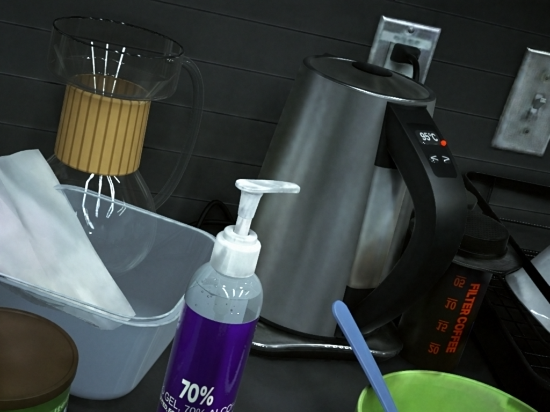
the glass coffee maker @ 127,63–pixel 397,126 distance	22.1 centimeters
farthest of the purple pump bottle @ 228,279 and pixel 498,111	pixel 498,111
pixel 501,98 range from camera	93.3 centimeters
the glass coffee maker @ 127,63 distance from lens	70.4 centimeters
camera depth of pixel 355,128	70.0 centimeters
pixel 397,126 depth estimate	68.6 centimeters
